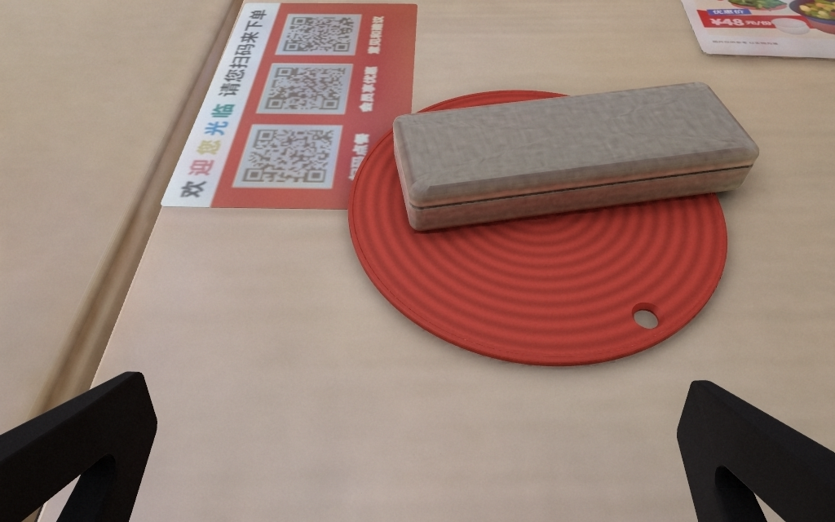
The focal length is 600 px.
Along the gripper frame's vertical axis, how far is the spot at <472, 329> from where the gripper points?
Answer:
The up/down offset of the spot at <472, 329> from the tool axis, in the gripper's frame, is 68 millimetres down.
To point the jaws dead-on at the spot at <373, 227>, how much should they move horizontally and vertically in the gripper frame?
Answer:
The alignment correction needed for the spot at <373, 227> in the gripper's frame is 24 millimetres to the left and 49 millimetres down.
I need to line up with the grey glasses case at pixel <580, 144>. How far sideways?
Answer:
71 millimetres to the right to line up with the grey glasses case at pixel <580, 144>.
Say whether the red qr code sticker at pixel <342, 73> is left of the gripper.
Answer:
yep
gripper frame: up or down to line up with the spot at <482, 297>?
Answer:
To aim directly at the spot at <482, 297>, the end effector must shift, in its own frame, down.
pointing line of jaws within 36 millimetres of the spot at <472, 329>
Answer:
nope
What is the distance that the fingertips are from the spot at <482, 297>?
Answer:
Close to 145 millimetres.
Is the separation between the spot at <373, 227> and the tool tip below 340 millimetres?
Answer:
yep
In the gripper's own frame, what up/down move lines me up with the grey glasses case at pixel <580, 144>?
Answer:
The up/down offset of the grey glasses case at pixel <580, 144> from the tool axis, in the end effector's frame, is 14 millimetres down.
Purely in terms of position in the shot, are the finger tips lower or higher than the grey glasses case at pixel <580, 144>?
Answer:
The finger tips are lower in the shot.
